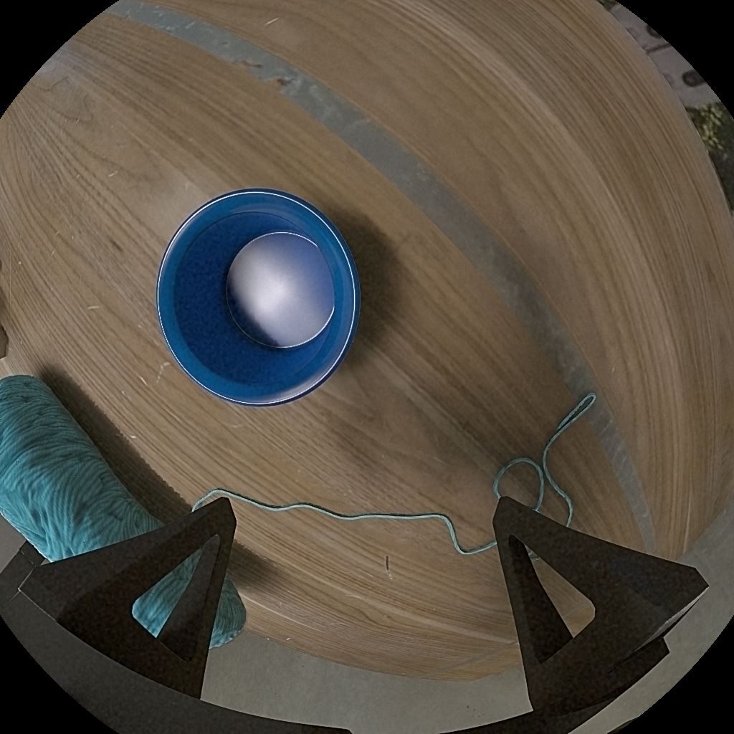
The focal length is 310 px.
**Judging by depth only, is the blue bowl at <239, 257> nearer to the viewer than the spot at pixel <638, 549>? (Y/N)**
Y

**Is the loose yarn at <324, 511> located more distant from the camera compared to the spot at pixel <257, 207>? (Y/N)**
Y

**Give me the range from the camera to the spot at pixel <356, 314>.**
~10.2 cm

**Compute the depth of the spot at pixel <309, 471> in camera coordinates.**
~17.9 cm

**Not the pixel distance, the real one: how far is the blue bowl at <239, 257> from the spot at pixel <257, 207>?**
~5.2 cm

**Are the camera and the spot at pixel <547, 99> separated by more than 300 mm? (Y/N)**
N

